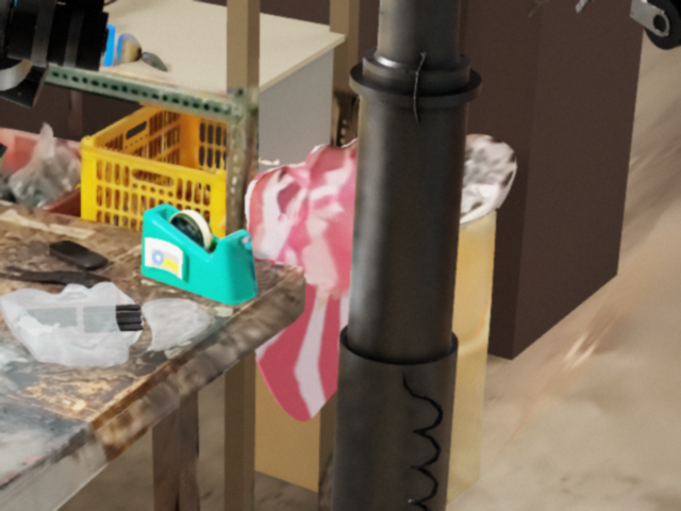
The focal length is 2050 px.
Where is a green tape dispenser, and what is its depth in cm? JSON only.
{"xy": [228, 275], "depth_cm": 313.9}
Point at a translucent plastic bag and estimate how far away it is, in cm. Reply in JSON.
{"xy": [28, 312], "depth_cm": 302.2}
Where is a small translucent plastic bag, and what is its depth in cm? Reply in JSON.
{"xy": [171, 315], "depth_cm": 308.3}
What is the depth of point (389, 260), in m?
2.619
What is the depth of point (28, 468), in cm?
268.2
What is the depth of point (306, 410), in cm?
353.3
